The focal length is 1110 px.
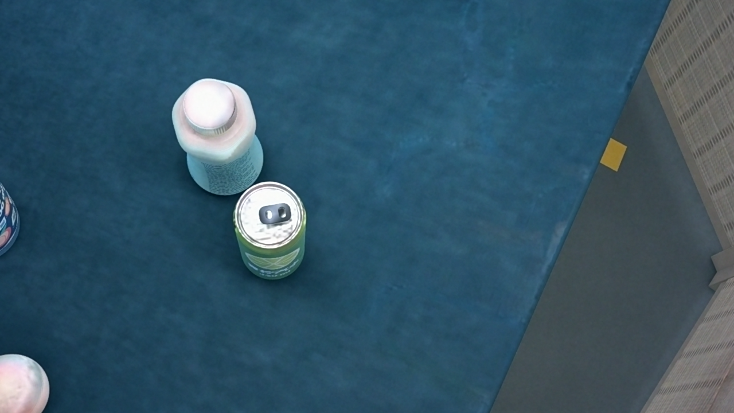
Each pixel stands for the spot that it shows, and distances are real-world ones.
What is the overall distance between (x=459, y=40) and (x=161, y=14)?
0.28 meters

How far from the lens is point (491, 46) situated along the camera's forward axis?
1046 mm

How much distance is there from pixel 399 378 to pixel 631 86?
352mm

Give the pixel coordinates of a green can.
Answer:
(276, 226)

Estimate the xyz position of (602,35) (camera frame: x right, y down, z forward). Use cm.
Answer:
(22.4, -16.2, 105.5)

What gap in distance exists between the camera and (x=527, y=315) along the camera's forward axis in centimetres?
99.1

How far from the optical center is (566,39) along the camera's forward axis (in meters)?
1.05

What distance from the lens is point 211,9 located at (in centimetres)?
103.7

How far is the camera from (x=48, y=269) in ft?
3.20

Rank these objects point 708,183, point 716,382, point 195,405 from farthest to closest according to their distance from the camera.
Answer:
point 708,183 → point 716,382 → point 195,405

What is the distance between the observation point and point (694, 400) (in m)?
1.47

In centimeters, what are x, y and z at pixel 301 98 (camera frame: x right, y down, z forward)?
(-6.1, -10.0, 102.3)

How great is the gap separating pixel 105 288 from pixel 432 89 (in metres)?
0.35

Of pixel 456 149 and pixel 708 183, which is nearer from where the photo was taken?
pixel 456 149

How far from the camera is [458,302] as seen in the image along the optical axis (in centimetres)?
99.0

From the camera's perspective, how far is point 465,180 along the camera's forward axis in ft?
3.33

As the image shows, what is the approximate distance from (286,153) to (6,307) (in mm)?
280

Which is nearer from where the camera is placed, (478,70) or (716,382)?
(478,70)
